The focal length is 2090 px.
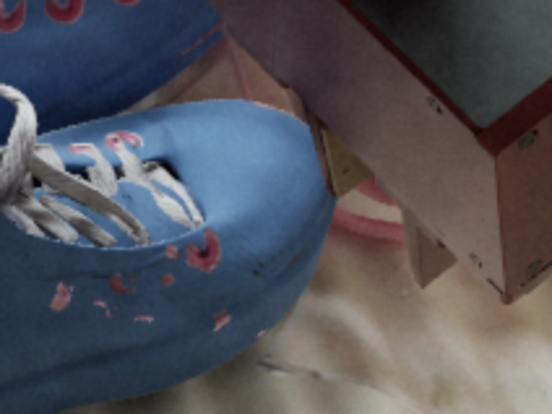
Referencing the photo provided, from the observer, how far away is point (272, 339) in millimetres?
697

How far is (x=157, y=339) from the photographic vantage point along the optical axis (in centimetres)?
63.6

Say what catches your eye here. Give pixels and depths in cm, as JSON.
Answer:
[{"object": "blue sneaker", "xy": [160, 253], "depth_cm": 62.4}]

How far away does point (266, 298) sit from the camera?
65.8 cm

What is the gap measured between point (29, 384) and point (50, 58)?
105mm

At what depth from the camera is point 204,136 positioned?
670 millimetres

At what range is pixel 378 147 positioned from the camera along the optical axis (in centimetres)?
48.3

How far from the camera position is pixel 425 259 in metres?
0.56

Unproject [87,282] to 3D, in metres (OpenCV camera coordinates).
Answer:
(-0.054, 0.022, 0.600)

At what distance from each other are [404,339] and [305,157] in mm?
83

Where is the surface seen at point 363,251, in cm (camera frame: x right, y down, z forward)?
(3.1, 1.6, 73.9)

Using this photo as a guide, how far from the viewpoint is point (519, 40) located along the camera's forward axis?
0.43 m

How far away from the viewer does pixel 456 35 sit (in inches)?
16.97
